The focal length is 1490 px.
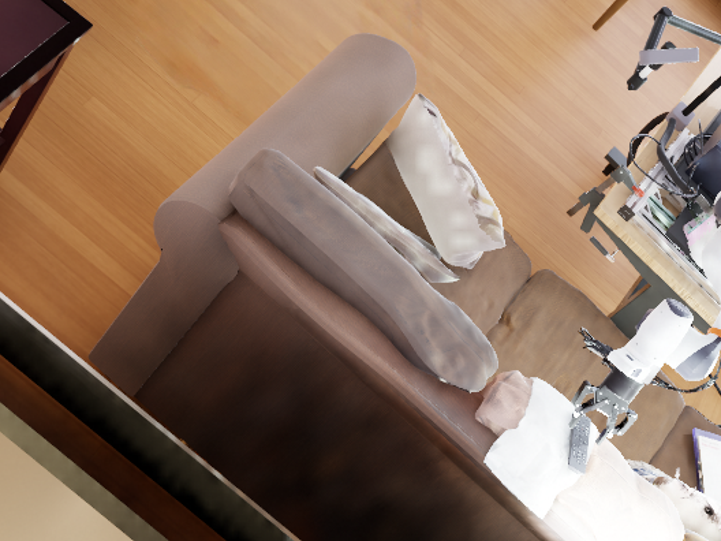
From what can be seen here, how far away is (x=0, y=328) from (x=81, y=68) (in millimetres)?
969

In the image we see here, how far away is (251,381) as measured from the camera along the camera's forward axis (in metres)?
3.423

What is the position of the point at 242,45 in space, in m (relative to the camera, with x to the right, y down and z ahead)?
(-0.363, -0.691, 4.587)

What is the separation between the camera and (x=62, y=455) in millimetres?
3560

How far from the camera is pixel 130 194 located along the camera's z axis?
406.3cm

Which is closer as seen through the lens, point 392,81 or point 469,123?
point 392,81

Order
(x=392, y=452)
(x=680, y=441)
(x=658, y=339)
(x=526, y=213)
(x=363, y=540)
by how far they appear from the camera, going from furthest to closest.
1. (x=526, y=213)
2. (x=680, y=441)
3. (x=363, y=540)
4. (x=392, y=452)
5. (x=658, y=339)

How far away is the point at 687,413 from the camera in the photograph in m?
4.030

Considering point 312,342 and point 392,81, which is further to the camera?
point 392,81

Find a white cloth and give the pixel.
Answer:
(544,447)

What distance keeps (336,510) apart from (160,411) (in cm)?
49.7

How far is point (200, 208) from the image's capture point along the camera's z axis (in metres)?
3.182

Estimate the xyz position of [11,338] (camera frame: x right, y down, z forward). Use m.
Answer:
(-0.821, 0.159, 3.549)

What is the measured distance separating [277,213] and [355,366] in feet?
1.239

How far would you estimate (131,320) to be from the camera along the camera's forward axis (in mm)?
3496

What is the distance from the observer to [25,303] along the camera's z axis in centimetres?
371.8

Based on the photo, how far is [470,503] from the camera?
129.91 inches

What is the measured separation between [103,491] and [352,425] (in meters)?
0.661
